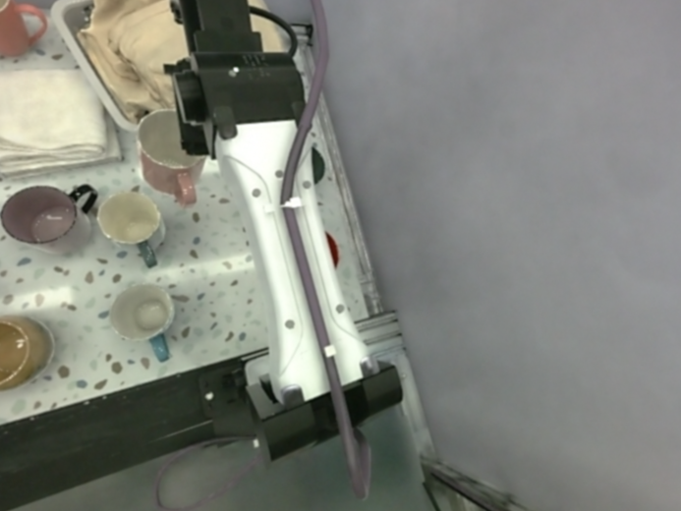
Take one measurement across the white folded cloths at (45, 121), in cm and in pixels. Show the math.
Physical size ≈ 18.0 cm
Opposite edges: (37, 69), (53, 172)
Size in pixels = √((53 - 37)² + (172 - 69)²) = 104 px
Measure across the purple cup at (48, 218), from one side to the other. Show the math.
Physical size ≈ 10.2 cm
Opposite edges: (48, 185), (50, 252)
Size in pixels = √((50 - 48)² + (252 - 185)²) = 67 px
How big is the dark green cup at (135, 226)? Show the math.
Physical size ≈ 8.7 cm
Opposite edges: (120, 247), (154, 201)
Size in pixels = √((154 - 120)² + (247 - 201)²) = 57 px
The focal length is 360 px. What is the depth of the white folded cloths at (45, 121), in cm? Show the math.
Distance from the camera = focal length × physical size / size in pixels = 360 × 18.0 / 104 = 62.3 cm
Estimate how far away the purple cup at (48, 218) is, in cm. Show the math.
Distance from the camera = focal length × physical size / size in pixels = 360 × 10.2 / 67 = 54.8 cm
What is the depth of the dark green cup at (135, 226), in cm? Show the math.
Distance from the camera = focal length × physical size / size in pixels = 360 × 8.7 / 57 = 54.9 cm
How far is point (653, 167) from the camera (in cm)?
31.5
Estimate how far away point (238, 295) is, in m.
0.666
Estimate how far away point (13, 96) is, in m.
0.593
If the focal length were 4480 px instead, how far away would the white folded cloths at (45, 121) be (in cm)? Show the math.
Distance from the camera = focal length × physical size / size in pixels = 4480 × 18.0 / 104 = 775.4 cm
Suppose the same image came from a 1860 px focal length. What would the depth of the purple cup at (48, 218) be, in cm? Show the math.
Distance from the camera = focal length × physical size / size in pixels = 1860 × 10.2 / 67 = 283.2 cm
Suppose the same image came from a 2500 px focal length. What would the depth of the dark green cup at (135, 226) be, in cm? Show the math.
Distance from the camera = focal length × physical size / size in pixels = 2500 × 8.7 / 57 = 381.6 cm
